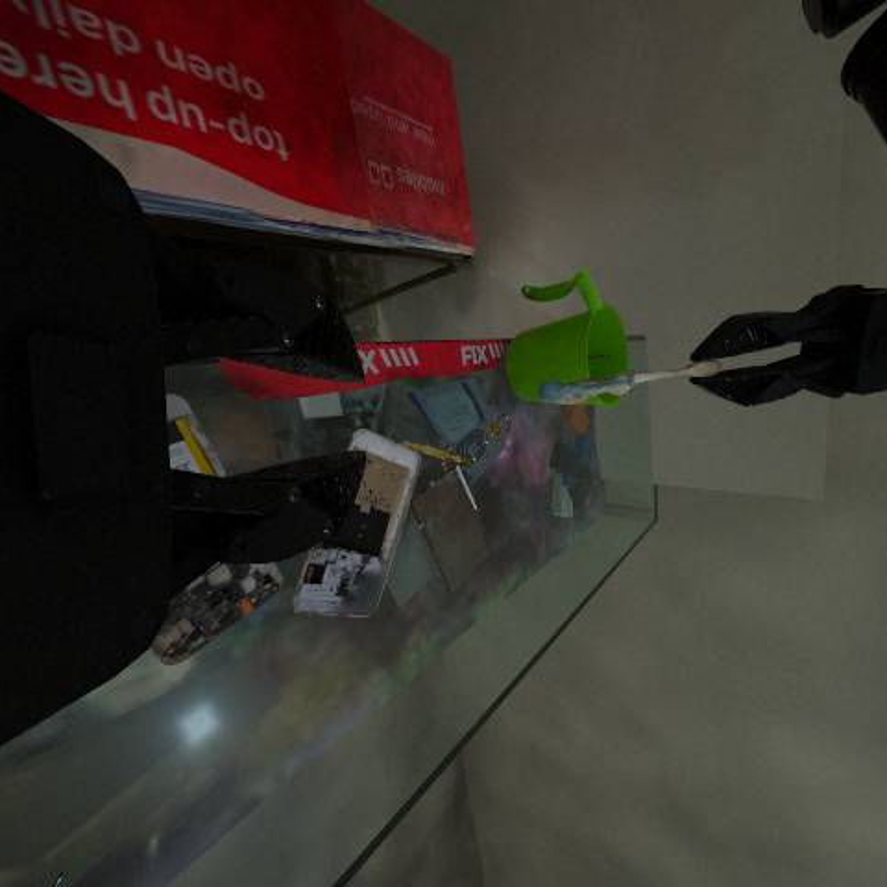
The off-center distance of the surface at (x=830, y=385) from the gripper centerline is 0.339 m to the right.
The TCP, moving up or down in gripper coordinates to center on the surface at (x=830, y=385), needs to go 0.027 m up.
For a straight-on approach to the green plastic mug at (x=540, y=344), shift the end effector 0.089 m to the right and 0.084 m up.
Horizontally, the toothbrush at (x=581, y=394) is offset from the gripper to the right.
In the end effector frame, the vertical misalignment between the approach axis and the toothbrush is 0.018 m up.
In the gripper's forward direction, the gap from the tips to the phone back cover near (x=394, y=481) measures 0.170 m.
